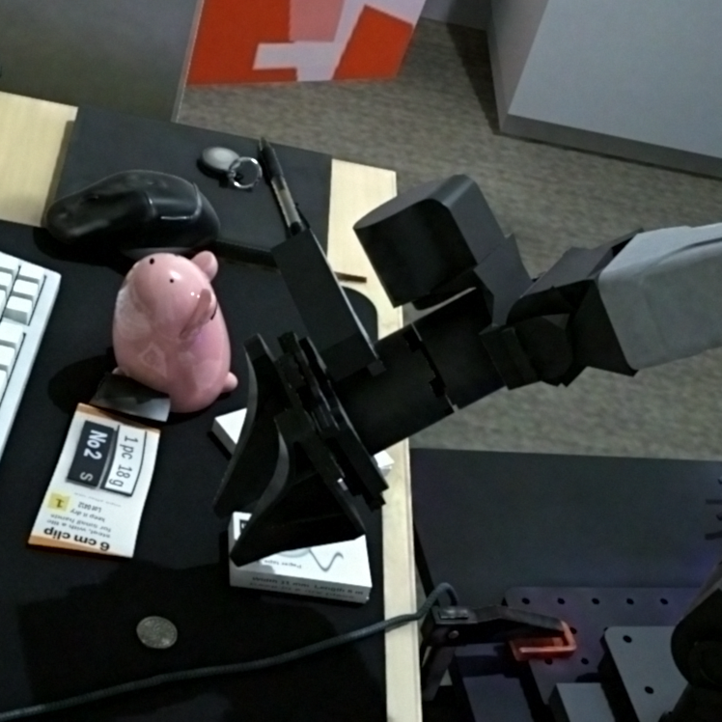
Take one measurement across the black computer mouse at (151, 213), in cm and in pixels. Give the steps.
True size ~ 12.5 cm
Endpoints: (46, 227), (212, 206)
Size in pixels = sqrt((212 - 46)**2 + (227 - 206)**2) = 167 px
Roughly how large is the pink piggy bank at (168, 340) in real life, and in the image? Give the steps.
True size ~ 11.3 cm
Endpoints: (154, 253), (181, 412)
Size in pixels = sqrt((181 - 154)**2 + (412 - 253)**2) = 161 px
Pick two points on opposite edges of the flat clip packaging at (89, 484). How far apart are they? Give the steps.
True size ~ 6.0 cm
Endpoints: (54, 473), (143, 503)
Size in pixels = sqrt((143 - 54)**2 + (503 - 473)**2) = 94 px
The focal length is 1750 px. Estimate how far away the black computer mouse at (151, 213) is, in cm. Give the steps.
Distance from the camera = focal length * true size / size in pixels = 1750 * 12.5 / 167 = 131.0 cm
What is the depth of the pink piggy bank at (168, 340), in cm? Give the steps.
Distance from the camera = focal length * true size / size in pixels = 1750 * 11.3 / 161 = 122.8 cm
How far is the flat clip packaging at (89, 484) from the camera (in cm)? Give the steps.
Distance from the camera = focal length * true size / size in pixels = 1750 * 6.0 / 94 = 111.7 cm
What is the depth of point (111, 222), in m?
1.277
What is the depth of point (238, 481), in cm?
103.8
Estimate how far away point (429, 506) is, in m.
1.227
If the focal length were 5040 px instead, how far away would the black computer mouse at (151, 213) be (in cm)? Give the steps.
Distance from the camera = focal length * true size / size in pixels = 5040 * 12.5 / 167 = 377.2 cm
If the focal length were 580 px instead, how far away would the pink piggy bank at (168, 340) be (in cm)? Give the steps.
Distance from the camera = focal length * true size / size in pixels = 580 * 11.3 / 161 = 40.7 cm
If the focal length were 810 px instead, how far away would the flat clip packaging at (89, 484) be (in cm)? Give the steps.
Distance from the camera = focal length * true size / size in pixels = 810 * 6.0 / 94 = 51.7 cm
